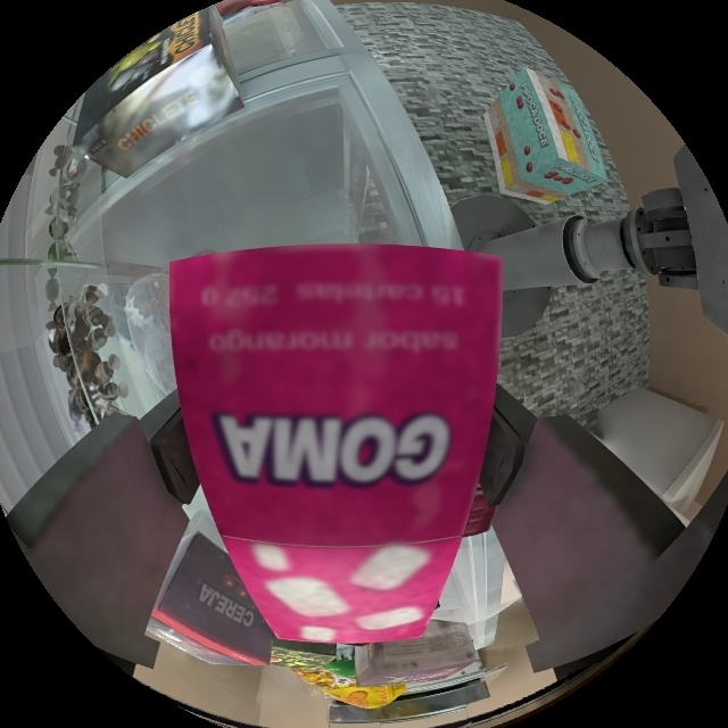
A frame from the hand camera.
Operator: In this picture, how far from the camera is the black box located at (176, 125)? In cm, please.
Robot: Close to 10.6 cm.
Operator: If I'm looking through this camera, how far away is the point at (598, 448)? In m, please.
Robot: 0.025 m or so.
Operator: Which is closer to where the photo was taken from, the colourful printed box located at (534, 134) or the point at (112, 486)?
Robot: The point at (112, 486), it seems.
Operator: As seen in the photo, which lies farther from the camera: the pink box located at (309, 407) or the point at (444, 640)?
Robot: the point at (444, 640)
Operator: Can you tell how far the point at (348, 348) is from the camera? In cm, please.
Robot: Roughly 3.8 cm from the viewpoint.
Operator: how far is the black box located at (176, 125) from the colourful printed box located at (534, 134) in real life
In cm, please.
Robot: Just about 130.0 cm.
